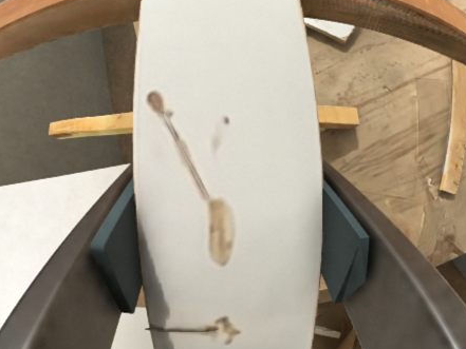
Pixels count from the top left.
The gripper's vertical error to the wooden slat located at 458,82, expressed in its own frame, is 7 centimetres up.
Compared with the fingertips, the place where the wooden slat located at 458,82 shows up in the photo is higher.
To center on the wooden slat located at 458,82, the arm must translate right.
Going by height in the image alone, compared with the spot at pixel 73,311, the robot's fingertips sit higher.
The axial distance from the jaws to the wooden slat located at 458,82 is 19 centimetres.
